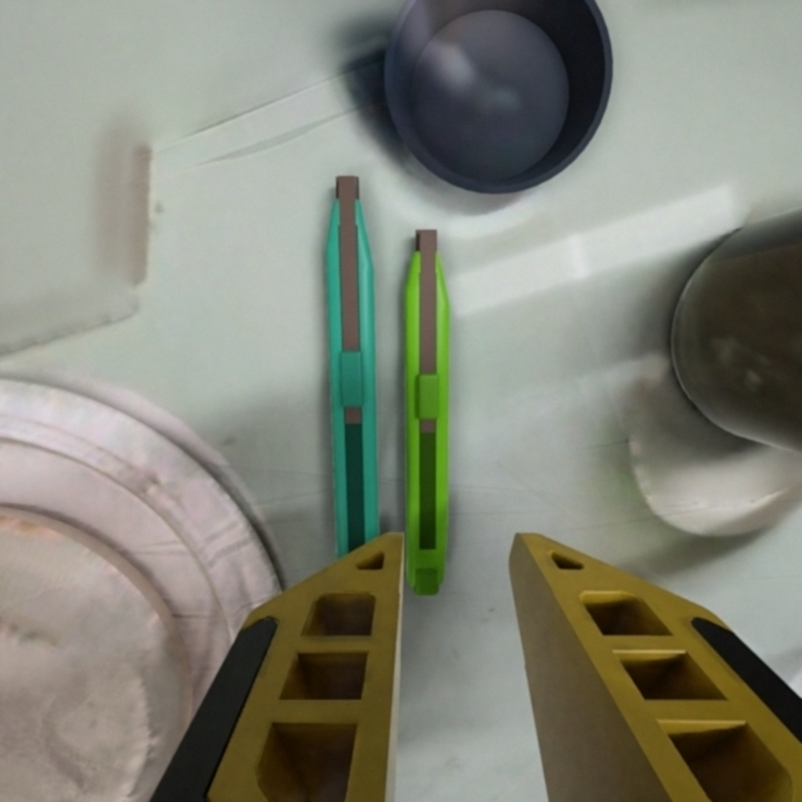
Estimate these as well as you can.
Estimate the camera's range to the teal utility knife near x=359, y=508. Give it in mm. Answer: roughly 129 mm
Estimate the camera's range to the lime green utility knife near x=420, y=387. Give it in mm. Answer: roughly 121 mm
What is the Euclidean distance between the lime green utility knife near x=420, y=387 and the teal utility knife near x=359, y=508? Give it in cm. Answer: roughly 4.2 cm
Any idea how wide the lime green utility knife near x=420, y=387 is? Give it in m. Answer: roughly 0.013 m
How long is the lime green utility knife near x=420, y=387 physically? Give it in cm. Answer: roughly 11.0 cm
